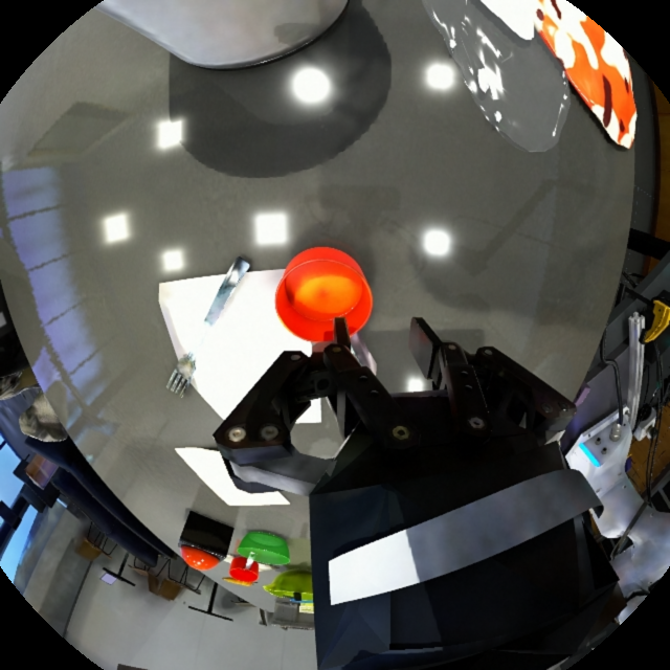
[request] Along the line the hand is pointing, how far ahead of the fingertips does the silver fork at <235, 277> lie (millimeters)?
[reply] about 77 millimeters
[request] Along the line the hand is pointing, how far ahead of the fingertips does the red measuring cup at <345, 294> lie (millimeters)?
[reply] about 73 millimeters
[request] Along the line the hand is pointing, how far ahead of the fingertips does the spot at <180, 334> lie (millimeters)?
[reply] about 91 millimeters
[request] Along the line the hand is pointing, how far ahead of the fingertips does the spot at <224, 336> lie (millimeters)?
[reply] about 87 millimeters
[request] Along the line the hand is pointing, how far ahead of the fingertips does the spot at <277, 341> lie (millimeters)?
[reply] about 83 millimeters
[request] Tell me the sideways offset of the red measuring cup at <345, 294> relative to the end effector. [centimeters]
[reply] 1.4 centimeters left
